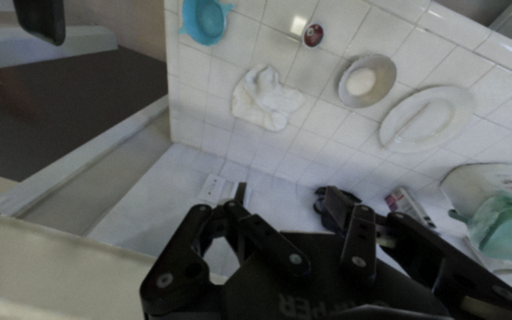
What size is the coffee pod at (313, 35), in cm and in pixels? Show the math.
Actual size ≈ 4.9 cm
Endpoints: (305, 27), (321, 43)
Size in pixels = √((321 − 305)² + (43 − 27)²) = 23 px
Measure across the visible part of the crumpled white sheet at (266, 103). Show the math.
Actual size ≈ 19.2 cm
Endpoints: (239, 81), (287, 120)
Size in pixels = √((287 − 239)² + (120 − 81)²) = 62 px
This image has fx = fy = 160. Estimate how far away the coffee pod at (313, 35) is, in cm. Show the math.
Depth = focal length × actual size / size in pixels = 160 × 4.9 / 23 = 34.1 cm
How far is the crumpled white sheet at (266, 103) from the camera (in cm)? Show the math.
Depth = focal length × actual size / size in pixels = 160 × 19.2 / 62 = 49.5 cm
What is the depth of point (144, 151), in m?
0.620
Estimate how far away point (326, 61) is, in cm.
43.7
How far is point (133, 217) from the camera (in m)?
0.450
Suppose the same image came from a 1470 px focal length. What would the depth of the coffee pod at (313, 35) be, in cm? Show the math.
Depth = focal length × actual size / size in pixels = 1470 × 4.9 / 23 = 313.2 cm
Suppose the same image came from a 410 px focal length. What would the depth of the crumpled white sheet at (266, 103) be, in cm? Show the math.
Depth = focal length × actual size / size in pixels = 410 × 19.2 / 62 = 127.0 cm
